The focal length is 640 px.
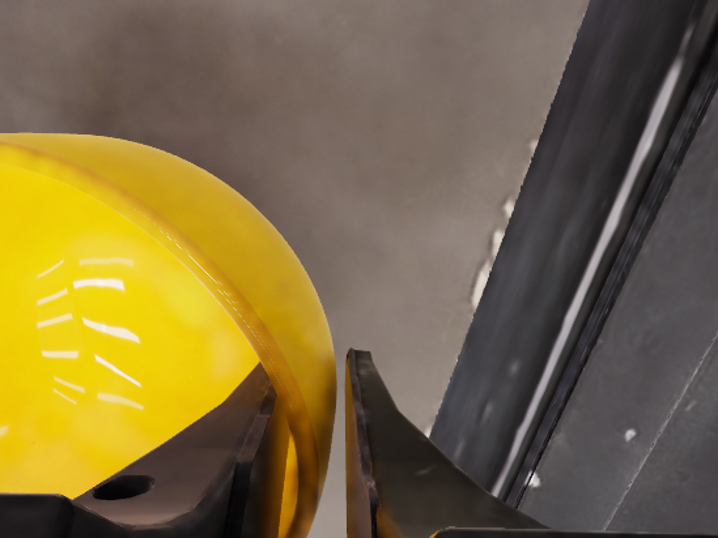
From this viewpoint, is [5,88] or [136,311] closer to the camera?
[136,311]

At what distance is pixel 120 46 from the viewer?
185 millimetres

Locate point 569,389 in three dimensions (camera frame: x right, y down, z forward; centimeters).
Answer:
(6.1, 3.5, 18.5)

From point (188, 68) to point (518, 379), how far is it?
0.448ft

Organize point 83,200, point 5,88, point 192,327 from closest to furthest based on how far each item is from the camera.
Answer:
point 83,200
point 192,327
point 5,88

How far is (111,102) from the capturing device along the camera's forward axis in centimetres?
19.3

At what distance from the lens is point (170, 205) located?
0.10m

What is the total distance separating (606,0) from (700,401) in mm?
108

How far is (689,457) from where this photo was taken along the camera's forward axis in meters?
0.18

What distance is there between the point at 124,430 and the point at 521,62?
0.469 feet

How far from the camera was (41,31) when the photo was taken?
19.0 cm

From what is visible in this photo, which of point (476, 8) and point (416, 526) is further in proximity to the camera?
point (476, 8)

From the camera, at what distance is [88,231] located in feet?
0.54

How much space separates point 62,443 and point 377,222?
0.345 feet

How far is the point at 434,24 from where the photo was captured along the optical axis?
0.520ft

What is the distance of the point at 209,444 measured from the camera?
90 mm

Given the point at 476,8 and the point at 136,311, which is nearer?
the point at 476,8

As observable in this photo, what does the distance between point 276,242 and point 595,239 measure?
0.10 m

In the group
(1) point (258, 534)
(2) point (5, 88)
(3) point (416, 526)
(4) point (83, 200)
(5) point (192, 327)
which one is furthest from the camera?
(2) point (5, 88)

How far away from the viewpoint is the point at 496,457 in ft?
0.71

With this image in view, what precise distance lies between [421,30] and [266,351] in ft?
0.32

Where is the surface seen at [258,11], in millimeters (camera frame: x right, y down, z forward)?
(-26, -68, 170)

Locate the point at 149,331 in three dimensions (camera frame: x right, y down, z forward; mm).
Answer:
(-59, 18, 179)
